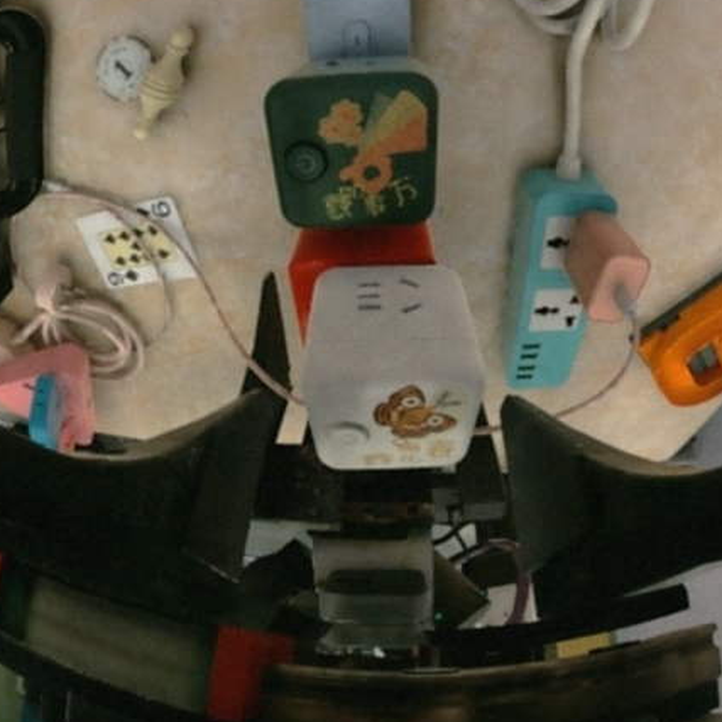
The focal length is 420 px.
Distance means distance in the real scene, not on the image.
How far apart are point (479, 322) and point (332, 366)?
198 millimetres

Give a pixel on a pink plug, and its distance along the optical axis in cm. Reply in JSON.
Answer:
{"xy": [606, 289], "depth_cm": 17.4}

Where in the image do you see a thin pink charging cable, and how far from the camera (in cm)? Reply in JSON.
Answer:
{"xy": [58, 185], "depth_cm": 21.2}

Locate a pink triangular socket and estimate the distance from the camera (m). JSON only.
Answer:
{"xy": [9, 389], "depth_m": 0.302}

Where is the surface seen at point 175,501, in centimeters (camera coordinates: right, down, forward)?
(-4.3, 3.2, 8.6)

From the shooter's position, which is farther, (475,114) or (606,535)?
(475,114)

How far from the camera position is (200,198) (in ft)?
0.757

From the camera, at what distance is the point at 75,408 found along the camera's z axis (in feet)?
1.108

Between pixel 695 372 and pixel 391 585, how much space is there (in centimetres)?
33.9

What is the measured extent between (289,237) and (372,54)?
128 mm

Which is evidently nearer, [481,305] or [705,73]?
[705,73]

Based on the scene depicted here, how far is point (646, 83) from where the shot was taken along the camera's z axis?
153mm

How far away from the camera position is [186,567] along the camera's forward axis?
0.089 meters

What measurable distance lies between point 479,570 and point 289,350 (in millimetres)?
289

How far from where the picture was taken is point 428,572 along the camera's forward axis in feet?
0.572

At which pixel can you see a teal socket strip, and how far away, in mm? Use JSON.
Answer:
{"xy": [536, 274], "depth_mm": 222}

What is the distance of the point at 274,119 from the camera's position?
117 mm

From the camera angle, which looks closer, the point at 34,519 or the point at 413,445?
the point at 34,519

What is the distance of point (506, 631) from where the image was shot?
0.065 meters

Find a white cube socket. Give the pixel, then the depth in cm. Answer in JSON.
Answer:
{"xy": [416, 340], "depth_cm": 12.7}

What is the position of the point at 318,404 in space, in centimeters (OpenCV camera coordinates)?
(-1.3, 1.3, 12.7)

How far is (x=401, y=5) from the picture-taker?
5.01 inches
